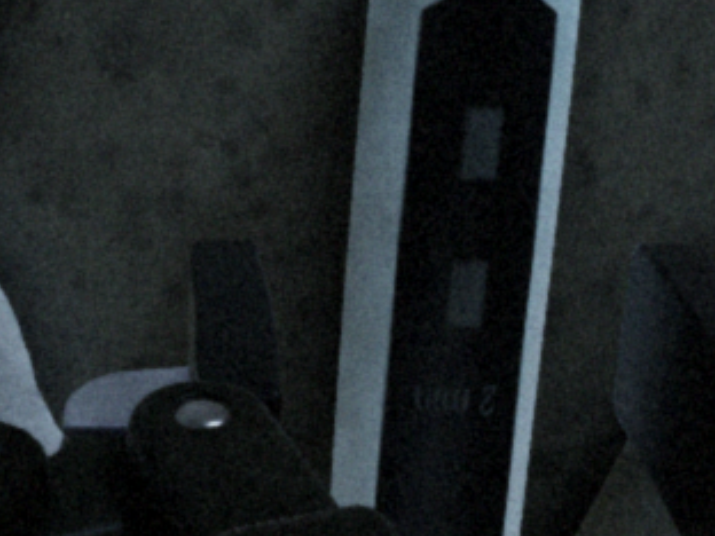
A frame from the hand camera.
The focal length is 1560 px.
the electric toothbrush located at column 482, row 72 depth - 17.0 centimeters
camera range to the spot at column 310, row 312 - 20.5 centimeters
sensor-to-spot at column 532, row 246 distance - 18.2 centimeters
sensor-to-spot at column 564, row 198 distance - 21.0 centimeters
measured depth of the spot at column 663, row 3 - 20.3 centimeters
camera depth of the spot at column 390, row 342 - 18.5 centimeters
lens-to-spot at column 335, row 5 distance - 18.8 centimeters
